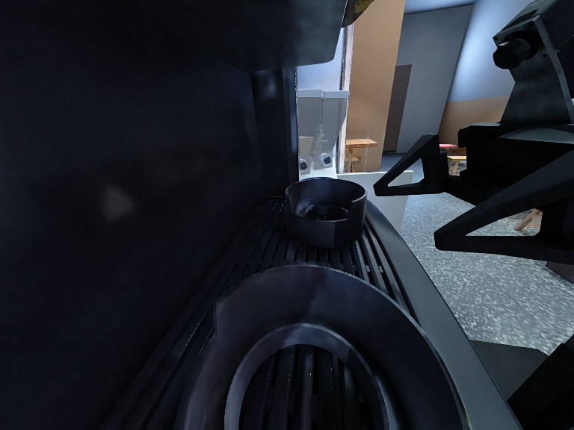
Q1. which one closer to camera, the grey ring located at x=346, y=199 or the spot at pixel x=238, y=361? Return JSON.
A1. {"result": "spot at pixel x=238, y=361"}

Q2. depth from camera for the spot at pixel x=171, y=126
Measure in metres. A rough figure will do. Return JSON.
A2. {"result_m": 0.10}

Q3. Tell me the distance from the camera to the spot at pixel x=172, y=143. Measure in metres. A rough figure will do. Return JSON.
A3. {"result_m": 0.10}

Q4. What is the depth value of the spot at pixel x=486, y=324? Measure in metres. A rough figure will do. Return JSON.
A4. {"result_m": 1.06}

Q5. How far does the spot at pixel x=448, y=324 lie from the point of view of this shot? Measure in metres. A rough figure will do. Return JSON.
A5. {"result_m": 0.09}

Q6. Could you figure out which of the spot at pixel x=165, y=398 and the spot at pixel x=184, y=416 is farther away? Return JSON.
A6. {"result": "spot at pixel x=165, y=398"}

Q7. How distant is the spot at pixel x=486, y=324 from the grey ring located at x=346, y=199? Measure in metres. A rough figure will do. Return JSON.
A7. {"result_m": 1.49}

